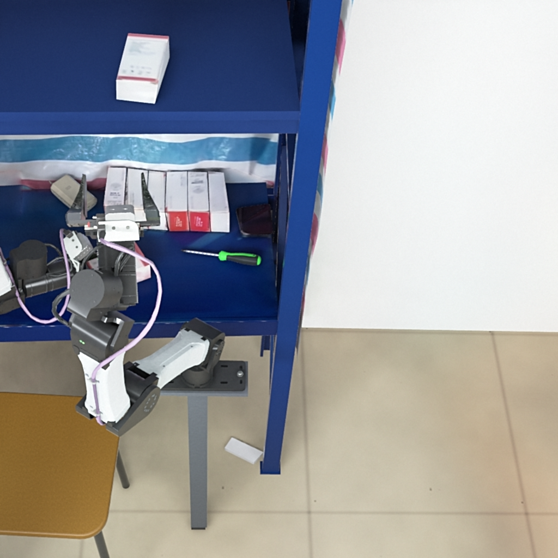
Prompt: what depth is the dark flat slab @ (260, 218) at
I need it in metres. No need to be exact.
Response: Roughly 2.3 m from the viewpoint.

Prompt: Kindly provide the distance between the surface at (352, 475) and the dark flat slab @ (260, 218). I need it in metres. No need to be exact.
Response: Somewhere around 0.8 m.

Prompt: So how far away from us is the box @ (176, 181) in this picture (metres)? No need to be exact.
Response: Looks like 2.3 m.

